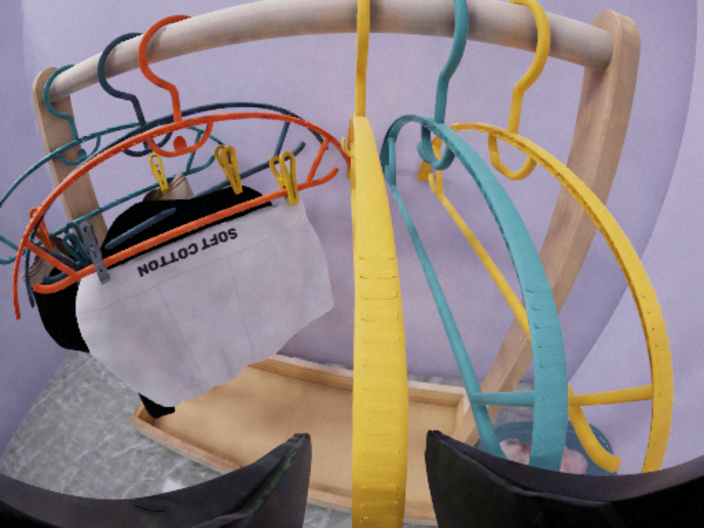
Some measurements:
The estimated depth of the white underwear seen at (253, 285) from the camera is 33 cm.
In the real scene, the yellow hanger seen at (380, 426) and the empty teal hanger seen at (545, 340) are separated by 5 cm, point to point.
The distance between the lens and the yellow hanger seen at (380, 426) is 7 cm.
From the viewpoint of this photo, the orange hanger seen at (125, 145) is 19 cm away.
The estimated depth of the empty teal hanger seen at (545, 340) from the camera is 8 cm.
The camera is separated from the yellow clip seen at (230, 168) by 30 cm.
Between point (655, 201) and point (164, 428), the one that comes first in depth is point (655, 201).
